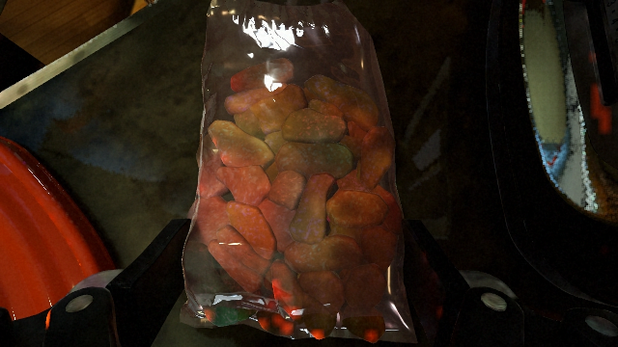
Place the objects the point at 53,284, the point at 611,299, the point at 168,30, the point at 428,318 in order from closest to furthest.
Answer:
the point at 428,318
the point at 611,299
the point at 53,284
the point at 168,30

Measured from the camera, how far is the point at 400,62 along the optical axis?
158mm

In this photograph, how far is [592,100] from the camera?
9.7 centimetres

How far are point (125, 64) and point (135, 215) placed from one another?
0.083 metres

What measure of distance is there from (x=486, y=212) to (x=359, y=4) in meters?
0.132

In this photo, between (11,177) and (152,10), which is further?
(152,10)

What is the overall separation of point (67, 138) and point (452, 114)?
19.7 centimetres

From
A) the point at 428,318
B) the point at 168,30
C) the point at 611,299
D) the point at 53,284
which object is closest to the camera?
the point at 428,318

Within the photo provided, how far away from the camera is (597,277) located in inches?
3.92

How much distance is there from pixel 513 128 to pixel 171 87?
0.538ft

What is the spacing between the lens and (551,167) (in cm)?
10.4

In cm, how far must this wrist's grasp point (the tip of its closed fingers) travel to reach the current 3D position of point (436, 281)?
5.9

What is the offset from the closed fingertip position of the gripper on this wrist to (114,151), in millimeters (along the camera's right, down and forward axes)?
(-92, -33, 24)

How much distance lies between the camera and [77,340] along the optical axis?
5.6 cm

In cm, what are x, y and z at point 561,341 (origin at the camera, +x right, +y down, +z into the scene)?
(5.4, 3.6, 6.2)

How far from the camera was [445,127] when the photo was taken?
149 mm

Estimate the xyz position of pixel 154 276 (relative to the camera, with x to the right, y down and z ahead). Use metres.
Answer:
(-0.044, 0.029, 0.083)

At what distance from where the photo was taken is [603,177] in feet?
0.294

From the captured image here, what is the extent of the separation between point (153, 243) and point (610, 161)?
0.144m

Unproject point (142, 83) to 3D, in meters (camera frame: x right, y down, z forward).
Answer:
(-0.089, -0.048, 0.154)

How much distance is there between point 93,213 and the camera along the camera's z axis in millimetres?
137

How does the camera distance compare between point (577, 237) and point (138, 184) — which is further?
point (138, 184)

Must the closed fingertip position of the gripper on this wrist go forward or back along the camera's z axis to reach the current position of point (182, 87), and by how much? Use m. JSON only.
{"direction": "forward", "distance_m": 0.033}

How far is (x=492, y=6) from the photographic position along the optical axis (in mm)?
158

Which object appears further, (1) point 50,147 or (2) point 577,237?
(1) point 50,147

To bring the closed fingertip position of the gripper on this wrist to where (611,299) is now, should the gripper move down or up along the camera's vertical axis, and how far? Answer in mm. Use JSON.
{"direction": "down", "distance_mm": 24}

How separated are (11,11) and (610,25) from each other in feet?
6.316
